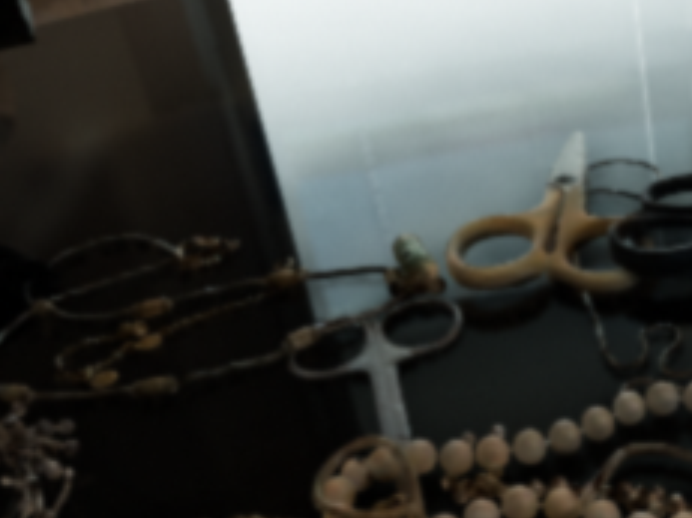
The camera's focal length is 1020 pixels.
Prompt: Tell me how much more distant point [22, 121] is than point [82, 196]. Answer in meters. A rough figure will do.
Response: 0.13 m

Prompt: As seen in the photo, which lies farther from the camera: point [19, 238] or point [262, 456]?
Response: Point [19, 238]

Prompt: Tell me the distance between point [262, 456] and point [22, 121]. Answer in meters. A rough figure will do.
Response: 0.37 m

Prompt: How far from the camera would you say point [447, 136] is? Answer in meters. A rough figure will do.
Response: 0.39 m

